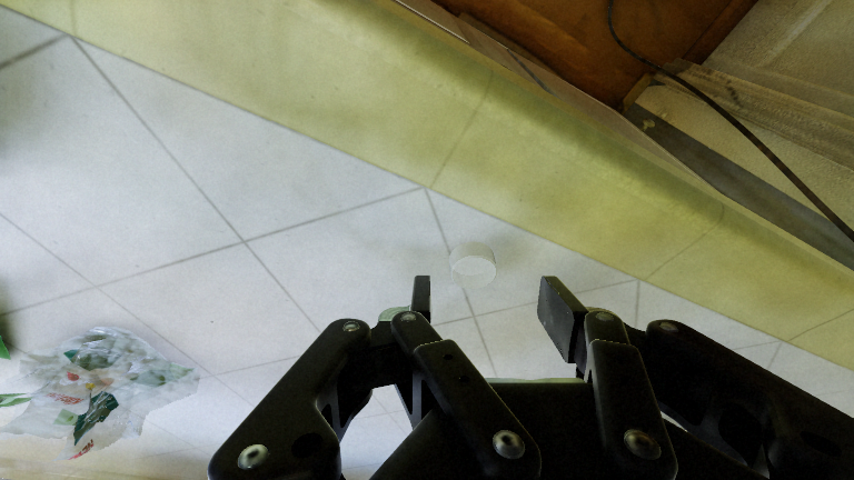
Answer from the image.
In the camera picture, the vertical way to aim at the crumpled clear plastic wrapper @ (57, 392) is down.
Compared with the fingertips, the short white cylinder @ (467, 271) sits off to the side by 0.3 centimeters to the left.
Expressed in the hand's own frame, the displacement to the spot at pixel (502, 249) is 1.8 centimeters to the right, 0.6 centimeters up and 4.2 centimeters forward.
The side-to-side move that centers the gripper on the crumpled clear plastic wrapper @ (57, 392) is 25.8 centimeters to the left.
Relative to the end effector, the spot at pixel (519, 346) falls on the right.
The forward offset of the short white cylinder @ (467, 271) from the gripper's fingertips along the gripper's axis is 3.1 centimeters.
The range from the camera to the crumpled clear plastic wrapper @ (57, 392) is 21.8 centimeters.
